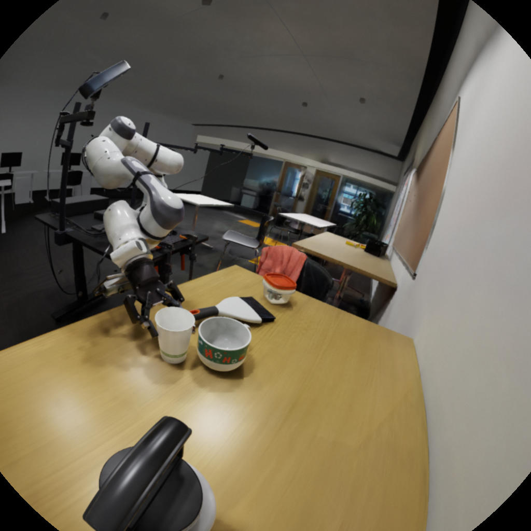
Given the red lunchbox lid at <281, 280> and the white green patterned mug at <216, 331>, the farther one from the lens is the red lunchbox lid.
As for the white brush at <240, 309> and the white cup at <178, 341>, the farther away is the white brush.
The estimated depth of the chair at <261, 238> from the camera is 95 inches.
